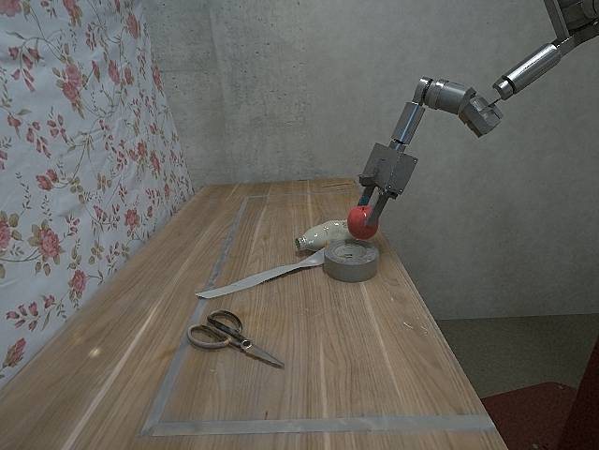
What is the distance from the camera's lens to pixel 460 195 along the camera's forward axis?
1628 mm

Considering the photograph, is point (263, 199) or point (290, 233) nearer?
point (290, 233)

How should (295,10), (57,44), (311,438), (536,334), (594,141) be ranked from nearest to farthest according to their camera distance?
(311,438)
(57,44)
(295,10)
(594,141)
(536,334)

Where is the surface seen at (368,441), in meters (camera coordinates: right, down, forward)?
(0.087, 0.274, 0.416)

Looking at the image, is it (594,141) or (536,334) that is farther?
(536,334)

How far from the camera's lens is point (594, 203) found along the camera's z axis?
1.64 metres

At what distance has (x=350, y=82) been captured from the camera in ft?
4.74

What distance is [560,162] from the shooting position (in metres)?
1.57

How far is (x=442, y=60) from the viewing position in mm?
1409

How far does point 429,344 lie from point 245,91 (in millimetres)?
1287

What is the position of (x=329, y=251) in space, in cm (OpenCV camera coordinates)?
(7.3, 6.4, 79.1)

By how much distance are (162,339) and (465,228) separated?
5.135ft

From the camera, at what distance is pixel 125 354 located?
579 millimetres

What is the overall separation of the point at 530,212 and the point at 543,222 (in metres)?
0.10

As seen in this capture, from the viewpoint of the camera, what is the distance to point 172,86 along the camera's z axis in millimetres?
1453

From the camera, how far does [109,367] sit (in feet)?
1.82

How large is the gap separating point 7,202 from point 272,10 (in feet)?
3.99
